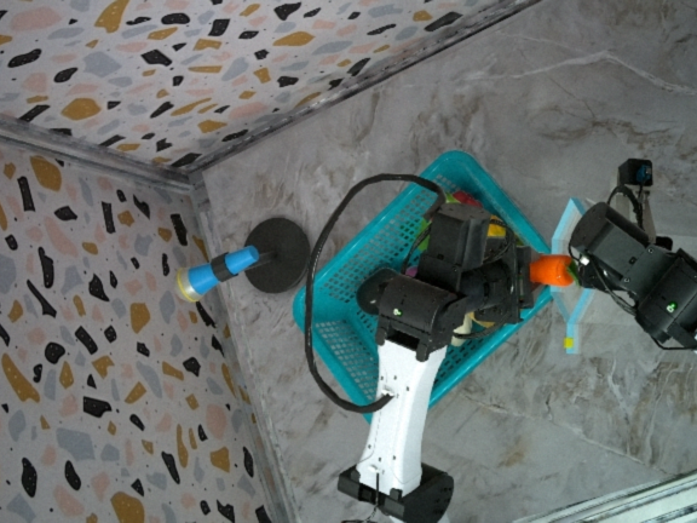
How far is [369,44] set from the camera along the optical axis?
203.0cm

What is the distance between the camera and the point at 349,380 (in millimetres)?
1917

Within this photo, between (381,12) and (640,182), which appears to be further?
(381,12)

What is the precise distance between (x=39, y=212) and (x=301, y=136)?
43.8cm

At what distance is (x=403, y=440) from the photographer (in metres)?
1.48

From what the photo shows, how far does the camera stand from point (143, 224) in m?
2.14

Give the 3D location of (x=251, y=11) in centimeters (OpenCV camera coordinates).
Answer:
(-13.1, -33.7, 182.1)

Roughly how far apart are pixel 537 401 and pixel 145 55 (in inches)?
28.51

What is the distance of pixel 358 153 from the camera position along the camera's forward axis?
2075mm

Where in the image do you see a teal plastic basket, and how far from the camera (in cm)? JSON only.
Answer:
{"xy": [333, 310], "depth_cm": 201.7}

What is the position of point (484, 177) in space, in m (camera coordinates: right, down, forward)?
(0.188, -0.116, 1.858)

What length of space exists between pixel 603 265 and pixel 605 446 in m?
0.52

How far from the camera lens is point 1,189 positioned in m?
1.86

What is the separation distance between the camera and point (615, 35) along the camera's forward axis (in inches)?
75.23

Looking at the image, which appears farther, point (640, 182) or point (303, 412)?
point (303, 412)

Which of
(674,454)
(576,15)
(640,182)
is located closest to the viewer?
(640,182)

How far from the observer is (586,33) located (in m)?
1.93

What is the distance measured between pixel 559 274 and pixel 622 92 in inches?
16.31
